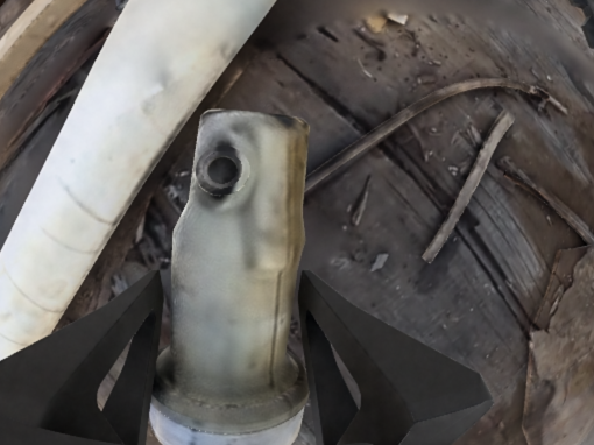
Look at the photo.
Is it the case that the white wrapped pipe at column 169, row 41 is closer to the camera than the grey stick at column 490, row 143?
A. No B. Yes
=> B
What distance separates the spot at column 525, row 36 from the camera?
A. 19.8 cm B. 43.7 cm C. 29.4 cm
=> A
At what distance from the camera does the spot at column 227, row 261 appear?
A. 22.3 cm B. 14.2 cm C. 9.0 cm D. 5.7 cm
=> C
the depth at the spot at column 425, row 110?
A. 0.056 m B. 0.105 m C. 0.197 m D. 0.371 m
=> C
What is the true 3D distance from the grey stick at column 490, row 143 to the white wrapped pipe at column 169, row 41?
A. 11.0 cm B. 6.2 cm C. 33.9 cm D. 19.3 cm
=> D
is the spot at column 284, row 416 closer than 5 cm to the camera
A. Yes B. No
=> B
